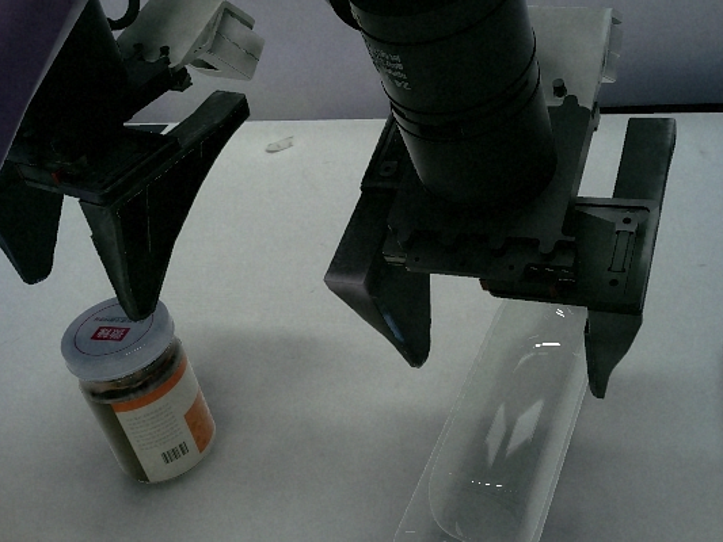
How far does point (567, 254) sit from the condiment jar near (147, 413)? Report lengths in cm. A rough figure will do. Number only.
26

If I'm looking through this camera, how far away is point (56, 267)? Report lengths in cm. A rough figure will do. Number only.
73

how far away is point (670, 198) from the camera in this shot
Report lengths in cm. A rough figure will do. Number only.
64

Can you tell how far the condiment jar near (147, 413) is from the camera? Report lengths in cm. A rough figure will do. Number only.
47

